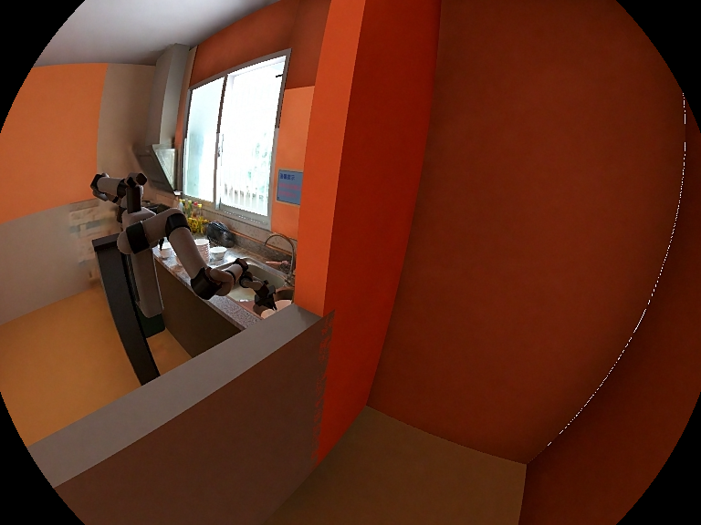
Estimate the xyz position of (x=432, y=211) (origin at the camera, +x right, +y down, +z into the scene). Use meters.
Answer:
(0.358, -0.222, 1.075)

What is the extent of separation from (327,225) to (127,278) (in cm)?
79.7

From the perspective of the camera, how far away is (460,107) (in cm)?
87.6

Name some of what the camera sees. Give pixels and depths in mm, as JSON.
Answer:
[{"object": "black plastic bag", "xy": [224, 234], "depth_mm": 1720}]

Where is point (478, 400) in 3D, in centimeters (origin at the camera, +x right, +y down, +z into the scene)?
(71.5, 77.1, 116.9)

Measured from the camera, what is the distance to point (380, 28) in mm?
451

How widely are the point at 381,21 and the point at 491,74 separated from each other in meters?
0.624

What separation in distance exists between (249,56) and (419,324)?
2.111 m

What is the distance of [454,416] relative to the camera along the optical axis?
1.275m

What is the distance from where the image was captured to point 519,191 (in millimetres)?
857

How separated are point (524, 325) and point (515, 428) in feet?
2.381

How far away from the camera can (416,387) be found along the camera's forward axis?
135.7cm

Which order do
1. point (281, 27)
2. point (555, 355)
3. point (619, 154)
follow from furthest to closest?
point (281, 27)
point (555, 355)
point (619, 154)

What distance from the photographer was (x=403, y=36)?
0.556m

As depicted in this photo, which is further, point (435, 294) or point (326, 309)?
point (435, 294)

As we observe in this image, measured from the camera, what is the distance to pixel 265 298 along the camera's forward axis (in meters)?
1.064

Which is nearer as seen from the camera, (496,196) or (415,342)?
(496,196)

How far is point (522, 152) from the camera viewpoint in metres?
0.805
